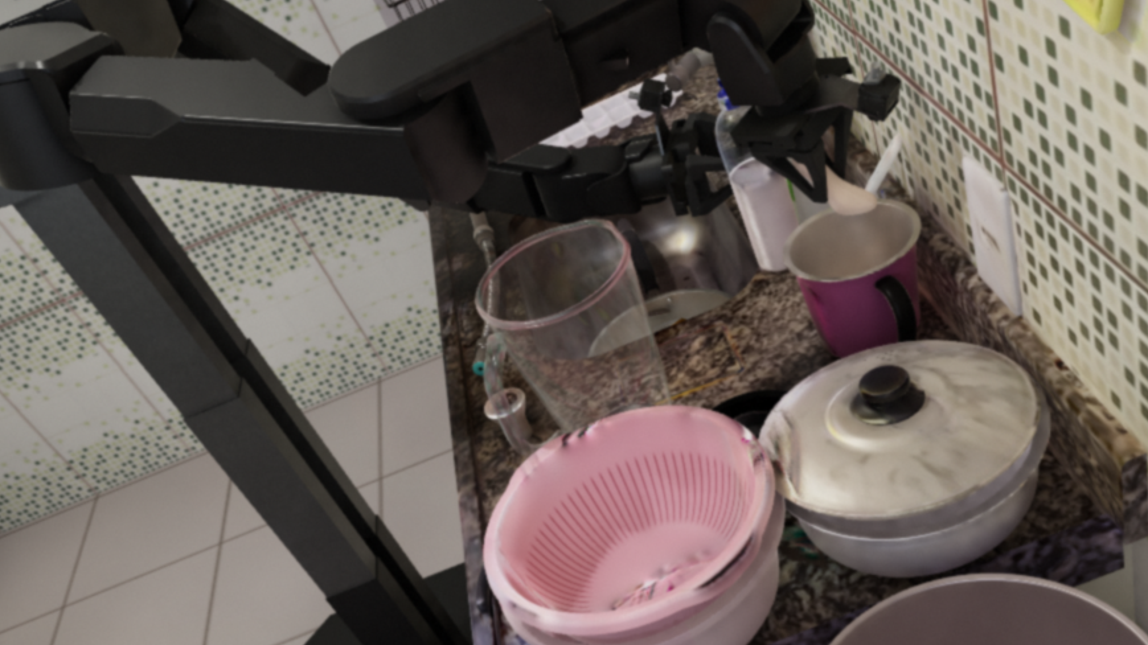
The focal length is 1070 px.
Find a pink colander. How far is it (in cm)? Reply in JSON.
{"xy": [585, 510], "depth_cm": 90.9}
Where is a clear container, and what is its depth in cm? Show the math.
Position in the image: (578, 350)
Opposite edges: (485, 357), (648, 312)
Size in the image = √((648 - 485)² + (357 - 312)²) = 169 px
True size ≈ 14.0 cm
Depth = focal length · true size / size in the image = 1070 · 14.0 / 169 = 88.6 cm
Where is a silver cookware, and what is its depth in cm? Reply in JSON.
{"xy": [898, 424], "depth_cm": 79.0}
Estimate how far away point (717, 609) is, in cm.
74.7
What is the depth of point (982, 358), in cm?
84.1
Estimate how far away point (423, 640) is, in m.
1.614
